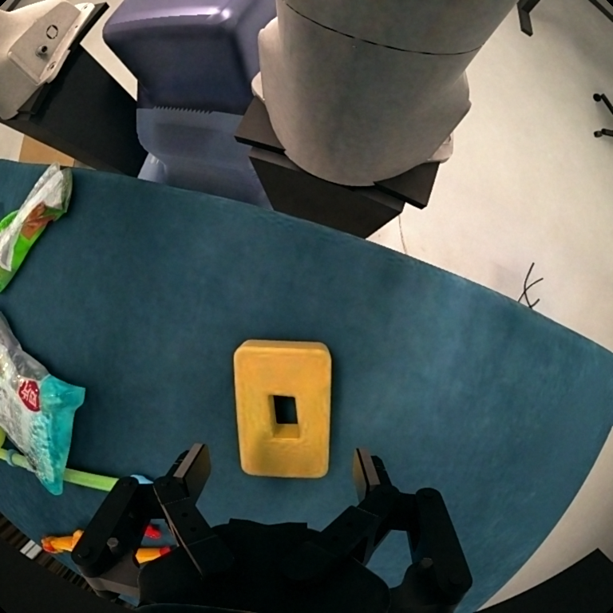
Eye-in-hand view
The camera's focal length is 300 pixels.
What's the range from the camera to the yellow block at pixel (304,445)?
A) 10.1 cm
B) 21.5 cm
B

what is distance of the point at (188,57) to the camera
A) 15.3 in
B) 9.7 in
B

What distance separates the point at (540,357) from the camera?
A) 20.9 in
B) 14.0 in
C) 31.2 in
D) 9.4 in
D

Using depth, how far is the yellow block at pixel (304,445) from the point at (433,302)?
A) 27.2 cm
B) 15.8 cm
B

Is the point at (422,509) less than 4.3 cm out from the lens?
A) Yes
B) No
B

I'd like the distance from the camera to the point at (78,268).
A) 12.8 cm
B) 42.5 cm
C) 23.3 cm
C

